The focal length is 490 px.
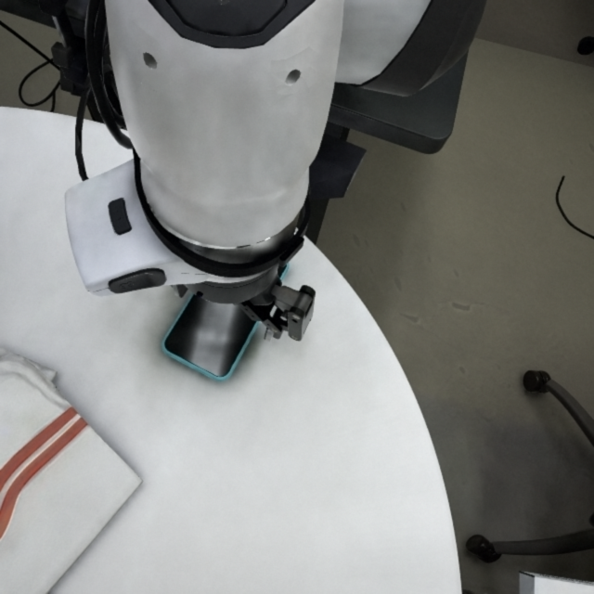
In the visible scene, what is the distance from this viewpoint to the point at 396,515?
441 mm

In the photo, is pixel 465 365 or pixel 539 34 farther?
pixel 539 34

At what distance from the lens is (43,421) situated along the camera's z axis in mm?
403

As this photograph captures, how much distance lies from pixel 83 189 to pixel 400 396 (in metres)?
0.338

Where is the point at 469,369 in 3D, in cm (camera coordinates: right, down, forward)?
(45.1, 19.1, 129.0)

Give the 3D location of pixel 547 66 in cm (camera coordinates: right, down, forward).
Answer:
(86.5, -79.8, 170.4)

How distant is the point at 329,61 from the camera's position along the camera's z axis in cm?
16.8

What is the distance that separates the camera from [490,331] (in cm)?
133.5

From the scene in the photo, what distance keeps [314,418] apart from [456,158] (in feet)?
4.195

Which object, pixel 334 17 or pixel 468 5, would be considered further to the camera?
pixel 468 5

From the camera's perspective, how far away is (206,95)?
0.156 m

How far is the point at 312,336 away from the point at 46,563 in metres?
0.289

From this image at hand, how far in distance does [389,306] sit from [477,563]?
639mm

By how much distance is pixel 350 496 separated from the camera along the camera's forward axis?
1.447ft

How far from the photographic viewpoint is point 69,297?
46.7 centimetres

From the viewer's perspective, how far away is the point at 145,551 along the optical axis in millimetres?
405

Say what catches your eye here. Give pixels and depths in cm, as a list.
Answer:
- desk chair (475, 543): 110.3 cm

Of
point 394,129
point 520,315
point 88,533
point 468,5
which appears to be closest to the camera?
point 468,5
